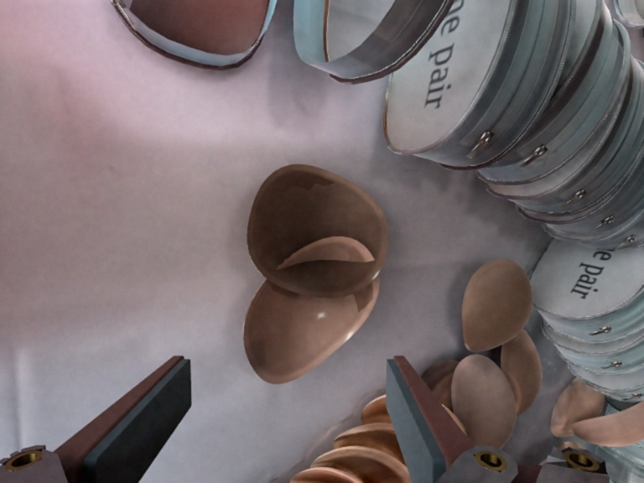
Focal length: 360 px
point-to-point distance the point at <578, 99>–the point at <163, 437> (m)	0.326
more distant of the point at <607, 151> / the point at <163, 437>	point at <607, 151>
farther target (the point at <493, 405>, the point at <199, 18>)	point at <493, 405>
depth reading for the point at <519, 58> (m)	0.224
foreground pick, the point at <578, 99> vs the point at <464, 415>	point at <578, 99>
spatial distance the point at <519, 58> to the point at <493, 405> (m)	0.341
